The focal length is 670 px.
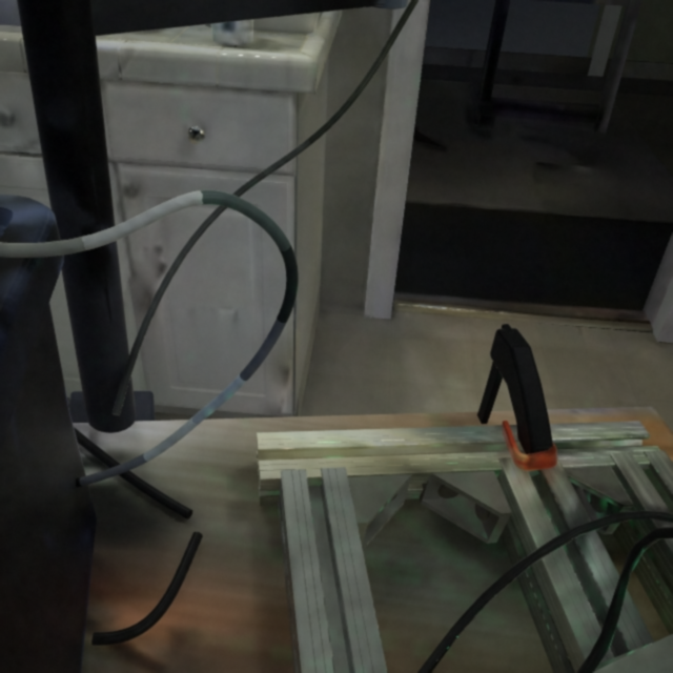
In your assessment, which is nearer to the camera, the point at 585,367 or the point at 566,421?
the point at 566,421

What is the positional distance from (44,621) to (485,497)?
0.23m

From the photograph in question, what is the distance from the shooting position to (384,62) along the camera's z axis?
5.513 feet

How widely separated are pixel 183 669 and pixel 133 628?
0.03 meters

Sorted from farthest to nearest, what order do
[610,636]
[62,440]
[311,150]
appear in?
1. [311,150]
2. [62,440]
3. [610,636]

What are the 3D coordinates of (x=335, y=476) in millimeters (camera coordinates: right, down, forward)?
(0, 79, 381)

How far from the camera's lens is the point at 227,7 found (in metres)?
0.34

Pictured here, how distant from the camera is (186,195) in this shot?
0.21 metres

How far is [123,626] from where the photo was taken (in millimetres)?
341

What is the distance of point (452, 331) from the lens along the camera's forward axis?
2092 mm

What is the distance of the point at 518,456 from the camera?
1.272ft

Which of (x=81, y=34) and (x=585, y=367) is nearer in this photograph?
(x=81, y=34)

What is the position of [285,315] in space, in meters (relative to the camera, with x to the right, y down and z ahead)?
(-0.020, -0.008, 0.266)

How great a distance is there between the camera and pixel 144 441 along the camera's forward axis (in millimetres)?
441

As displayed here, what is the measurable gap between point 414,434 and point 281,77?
2.845 ft

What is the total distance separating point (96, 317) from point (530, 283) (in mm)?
2125

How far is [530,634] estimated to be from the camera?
13.93 inches
